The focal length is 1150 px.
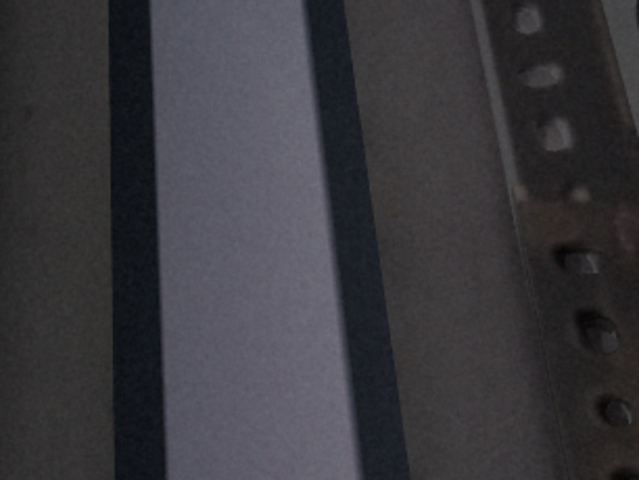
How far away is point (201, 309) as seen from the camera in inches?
8.54

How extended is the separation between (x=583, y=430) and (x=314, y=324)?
0.072 m

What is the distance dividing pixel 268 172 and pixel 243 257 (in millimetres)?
21

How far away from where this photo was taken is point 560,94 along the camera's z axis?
305 millimetres

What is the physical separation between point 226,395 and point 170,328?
17mm

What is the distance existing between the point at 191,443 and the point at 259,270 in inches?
1.50

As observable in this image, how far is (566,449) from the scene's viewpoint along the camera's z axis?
0.249 metres

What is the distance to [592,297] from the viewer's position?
270 mm

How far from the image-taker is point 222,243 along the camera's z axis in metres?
0.225

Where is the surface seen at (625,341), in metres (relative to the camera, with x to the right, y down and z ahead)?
(0.068, 0.023, 0.264)

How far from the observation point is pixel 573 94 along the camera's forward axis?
0.305 m

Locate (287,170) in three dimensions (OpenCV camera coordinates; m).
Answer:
(-0.007, -0.014, 0.235)

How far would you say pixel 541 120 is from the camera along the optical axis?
0.985ft

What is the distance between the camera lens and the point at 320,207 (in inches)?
9.08

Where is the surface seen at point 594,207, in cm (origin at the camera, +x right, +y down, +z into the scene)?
(6.5, -0.7, 28.4)

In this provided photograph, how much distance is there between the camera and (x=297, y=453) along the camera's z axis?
20.3 centimetres

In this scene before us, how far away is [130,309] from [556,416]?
10.0 centimetres
